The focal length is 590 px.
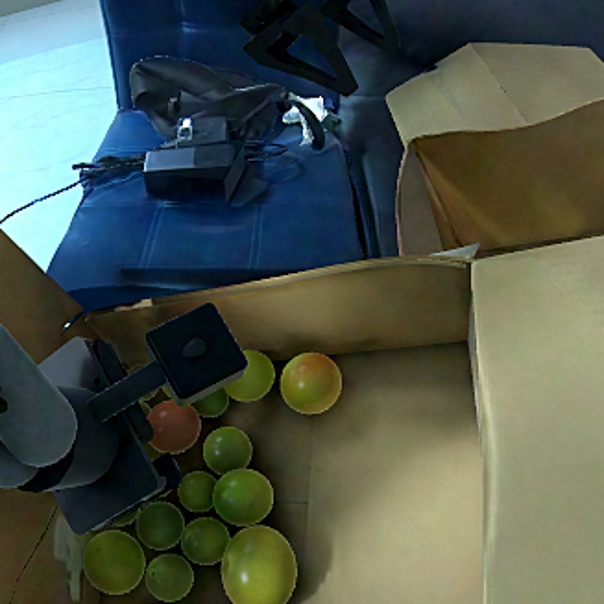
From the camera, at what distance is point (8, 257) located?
0.386m

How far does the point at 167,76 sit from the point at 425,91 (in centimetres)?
41.9

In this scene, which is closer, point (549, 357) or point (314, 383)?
point (549, 357)

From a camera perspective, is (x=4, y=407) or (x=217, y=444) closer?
(x=4, y=407)

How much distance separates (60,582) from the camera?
0.385m

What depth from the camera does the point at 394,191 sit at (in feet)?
2.997

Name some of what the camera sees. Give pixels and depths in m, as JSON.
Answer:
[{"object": "black bag", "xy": [204, 93], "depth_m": 0.914}, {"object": "yellow green tomato", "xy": [244, 569], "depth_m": 0.361}]

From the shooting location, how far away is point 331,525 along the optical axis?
0.416 metres

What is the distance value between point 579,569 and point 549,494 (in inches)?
1.79

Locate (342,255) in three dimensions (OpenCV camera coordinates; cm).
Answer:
(5.4, -6.1, 77.3)

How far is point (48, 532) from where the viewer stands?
38.4 centimetres

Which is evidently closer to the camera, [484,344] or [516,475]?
[516,475]

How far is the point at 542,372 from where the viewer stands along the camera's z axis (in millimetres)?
327

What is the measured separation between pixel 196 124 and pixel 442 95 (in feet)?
1.251

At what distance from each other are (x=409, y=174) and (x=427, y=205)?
0.081 metres

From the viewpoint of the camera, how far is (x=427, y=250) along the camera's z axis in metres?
0.653

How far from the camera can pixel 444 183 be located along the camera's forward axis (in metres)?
0.691

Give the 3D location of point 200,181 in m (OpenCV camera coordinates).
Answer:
(-0.139, -0.169, 0.803)
